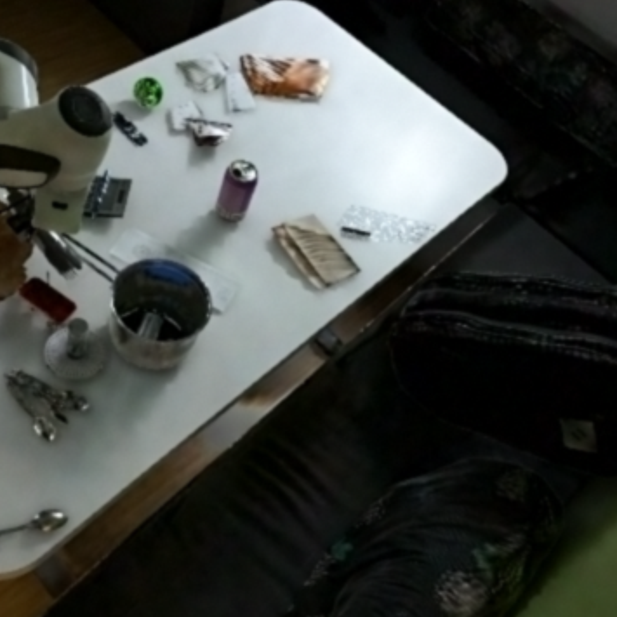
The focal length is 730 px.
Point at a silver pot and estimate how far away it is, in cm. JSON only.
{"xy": [138, 289], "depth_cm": 131.3}
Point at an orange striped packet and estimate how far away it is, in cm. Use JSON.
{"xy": [306, 77], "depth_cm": 178.4}
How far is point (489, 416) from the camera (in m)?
1.422
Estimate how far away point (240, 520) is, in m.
1.377
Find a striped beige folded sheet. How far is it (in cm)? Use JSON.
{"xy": [334, 268], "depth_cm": 147.1}
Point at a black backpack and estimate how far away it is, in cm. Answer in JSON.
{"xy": [550, 358], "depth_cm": 132.8}
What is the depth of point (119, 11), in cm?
276.8
